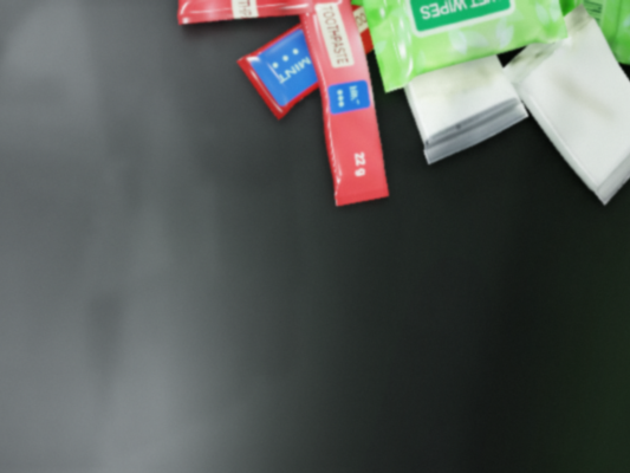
Determine whether the spot at (335, 431) is positioned at a distance of less than 30 in from the camera. Write 1 for yes and 0 for no.
Answer:
1
Depth ordering question: the spot at (472, 439) in front of the spot at (66, 384) relative to the camera? Write 1 for yes and 0 for no.
Answer:
0
distance from camera to the white flat packet at (452, 98)?
Answer:
15.4 in
Work out which of the spot at (192, 444) and the spot at (580, 59) is closer to the camera.
Answer:
the spot at (192, 444)
Less than 6 in between the lens and the red toothpaste sachet at (352, 115)? Write 1 for yes and 0 for no.
Answer:
0
So how far away from us is the spot at (206, 241) in this picture?
Answer:
14.0 in
Are the camera and the spot at (521, 360) separated by more than 27 in? Write 1 for yes and 0 for no.
Answer:
0
